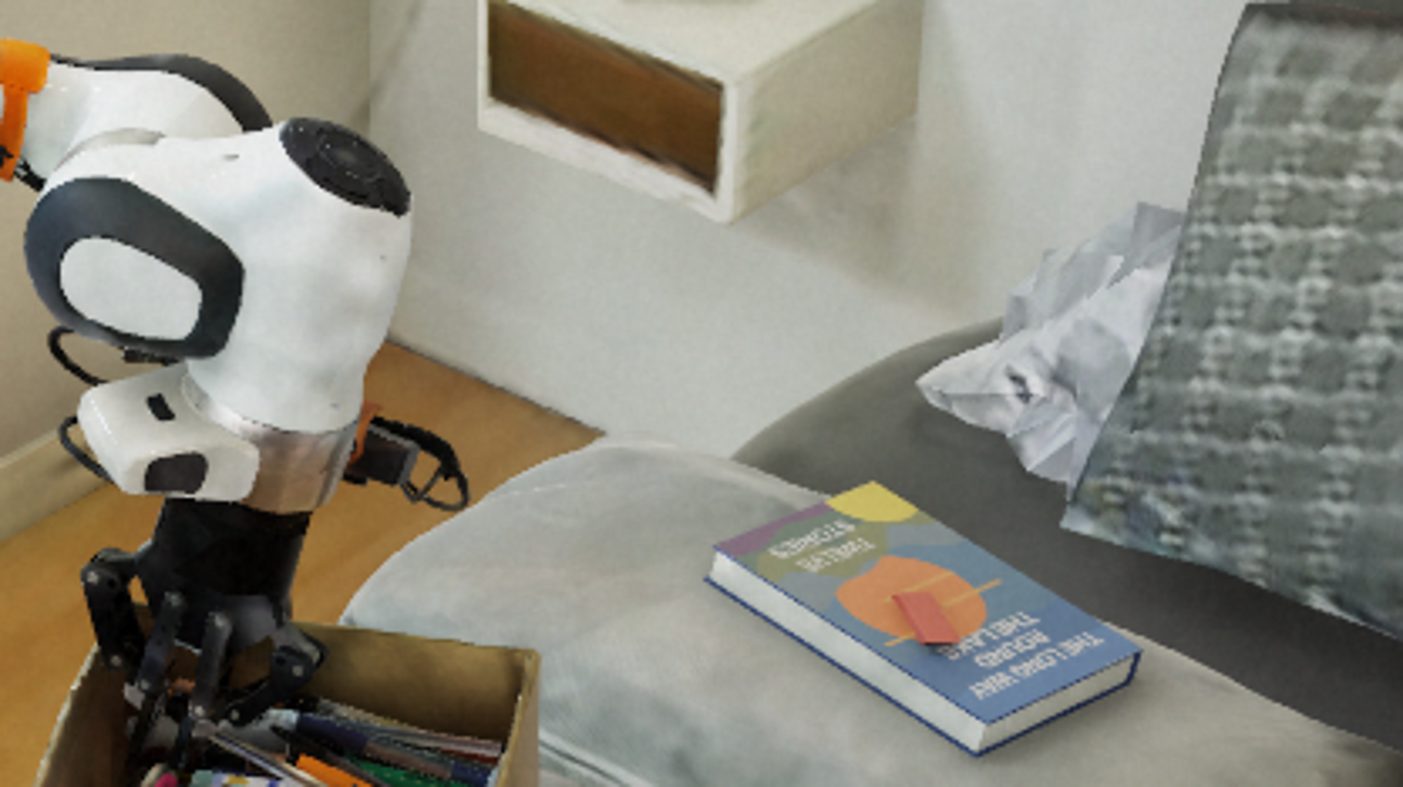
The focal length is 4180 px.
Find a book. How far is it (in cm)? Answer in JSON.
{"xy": [839, 570], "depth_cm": 279.3}
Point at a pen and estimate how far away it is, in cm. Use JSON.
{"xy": [459, 771], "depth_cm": 219.3}
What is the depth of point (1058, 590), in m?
3.31
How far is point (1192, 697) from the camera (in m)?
2.80
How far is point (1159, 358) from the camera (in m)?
3.24
